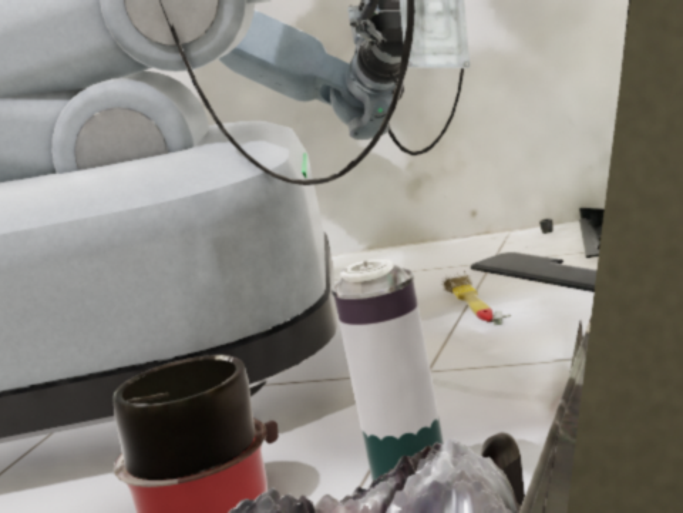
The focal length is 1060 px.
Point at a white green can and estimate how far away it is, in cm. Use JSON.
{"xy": [403, 389], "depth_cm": 84.8}
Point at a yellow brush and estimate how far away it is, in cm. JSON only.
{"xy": [468, 292], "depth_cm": 137.1}
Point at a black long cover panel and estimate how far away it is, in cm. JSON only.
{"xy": [585, 278], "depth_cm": 135.0}
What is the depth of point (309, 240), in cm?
111.2
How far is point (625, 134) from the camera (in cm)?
46.9
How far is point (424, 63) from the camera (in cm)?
121.3
